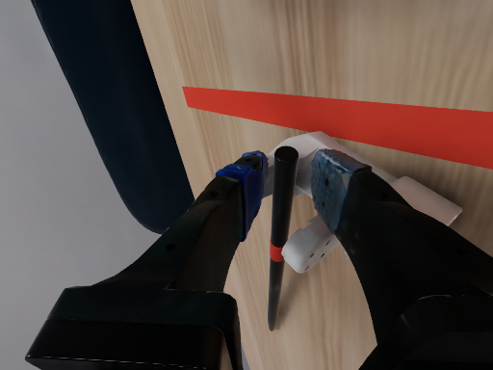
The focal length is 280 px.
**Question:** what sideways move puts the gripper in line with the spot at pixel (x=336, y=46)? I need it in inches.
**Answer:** 0.8 inches to the right.

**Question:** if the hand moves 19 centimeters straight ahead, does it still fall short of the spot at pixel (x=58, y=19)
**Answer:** Yes.

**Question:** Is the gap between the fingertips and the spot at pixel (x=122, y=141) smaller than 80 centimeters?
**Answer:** Yes.

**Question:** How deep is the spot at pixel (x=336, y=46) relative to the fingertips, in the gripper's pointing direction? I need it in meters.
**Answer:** 0.036 meters.

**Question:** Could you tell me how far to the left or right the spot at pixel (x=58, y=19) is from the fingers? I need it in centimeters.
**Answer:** 25.1 centimeters to the left.

